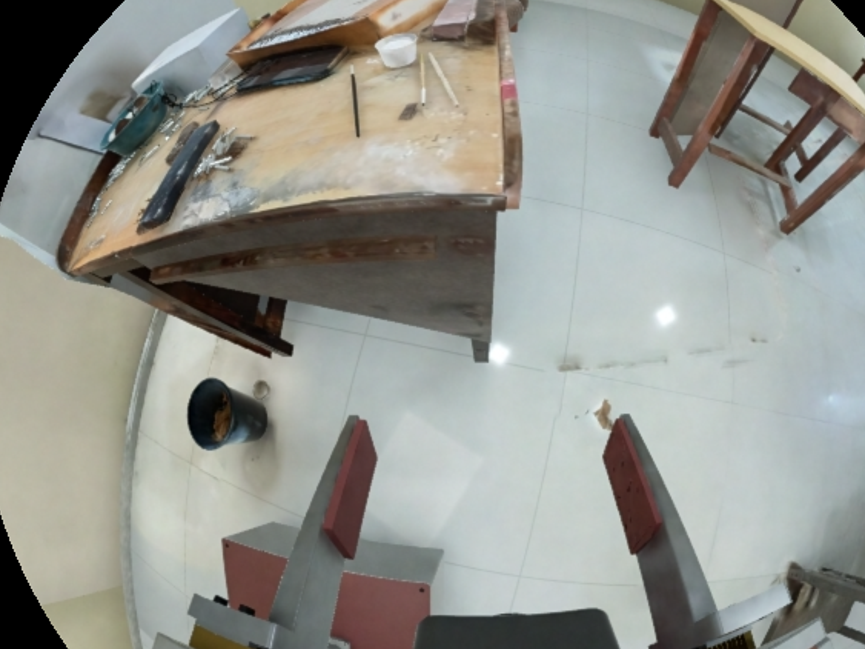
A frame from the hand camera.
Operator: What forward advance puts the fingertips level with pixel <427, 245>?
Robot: Estimated 24.5 centimeters.
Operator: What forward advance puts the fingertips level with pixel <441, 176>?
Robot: Estimated 21.7 centimeters.
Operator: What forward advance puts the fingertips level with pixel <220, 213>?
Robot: Estimated 21.9 centimeters.
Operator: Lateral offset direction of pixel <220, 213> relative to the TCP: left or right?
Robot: Left, as far as I can tell.
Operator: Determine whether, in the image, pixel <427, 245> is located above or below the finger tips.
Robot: In the image, pixel <427, 245> is above the finger tips.
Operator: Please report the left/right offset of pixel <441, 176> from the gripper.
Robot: Roughly 3.4 centimeters left.
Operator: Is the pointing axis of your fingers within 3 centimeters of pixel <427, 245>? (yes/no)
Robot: No
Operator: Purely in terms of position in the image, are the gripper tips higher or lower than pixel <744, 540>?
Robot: The gripper tips are higher in the image.
